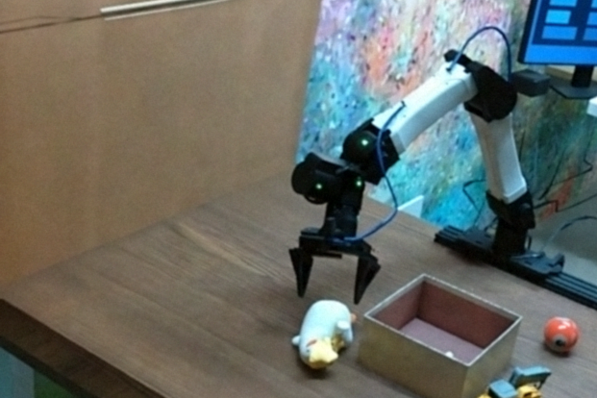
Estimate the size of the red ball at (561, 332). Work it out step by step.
Physical size ≈ 5.8 cm
Edges: (561, 317), (561, 351)
Size in the image = 351 - 317 = 34 px
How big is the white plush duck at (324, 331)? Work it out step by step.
Physical size ≈ 11.2 cm
Edges: (302, 358), (346, 307)
Size in the image = √((346 - 302)² + (358 - 307)²) = 67 px
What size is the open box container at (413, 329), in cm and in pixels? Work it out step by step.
Physical size ≈ 23.2 cm
Edges: (371, 310), (500, 371)
Size in the image = √((500 - 371)² + (371 - 310)²) = 143 px
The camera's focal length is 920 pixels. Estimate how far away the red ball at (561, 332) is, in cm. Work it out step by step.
Depth = focal length × physical size / size in the image = 920 × 5.8 / 34 = 156.9 cm
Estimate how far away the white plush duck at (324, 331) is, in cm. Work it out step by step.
Depth = focal length × physical size / size in the image = 920 × 11.2 / 67 = 153.8 cm
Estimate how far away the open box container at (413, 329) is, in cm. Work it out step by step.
Depth = focal length × physical size / size in the image = 920 × 23.2 / 143 = 149.3 cm
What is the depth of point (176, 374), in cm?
138.8
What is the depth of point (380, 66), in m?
2.309
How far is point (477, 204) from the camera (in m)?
3.205
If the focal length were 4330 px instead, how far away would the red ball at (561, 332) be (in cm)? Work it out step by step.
Depth = focal length × physical size / size in the image = 4330 × 5.8 / 34 = 738.6 cm
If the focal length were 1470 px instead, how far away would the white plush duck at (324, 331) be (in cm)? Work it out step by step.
Depth = focal length × physical size / size in the image = 1470 × 11.2 / 67 = 245.7 cm
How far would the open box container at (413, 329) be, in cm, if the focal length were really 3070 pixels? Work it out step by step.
Depth = focal length × physical size / size in the image = 3070 × 23.2 / 143 = 498.1 cm
